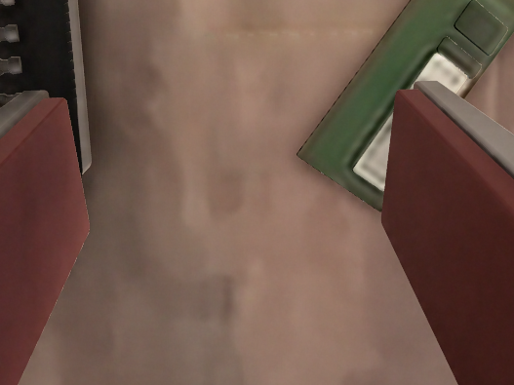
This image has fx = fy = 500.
From the hand's current position, the point at x=73, y=56 is to the left.
To bring the jaws onto the point at x=153, y=53 vertically in the wrist view, the gripper should travel 4 mm up.
The point at x=73, y=56 lies at roughly 110 mm from the camera.
Measured sideways from the fingers, the position of the point at x=153, y=53 is 20 mm left.
The distance between the lens and the point at x=153, y=53 is 126 mm.
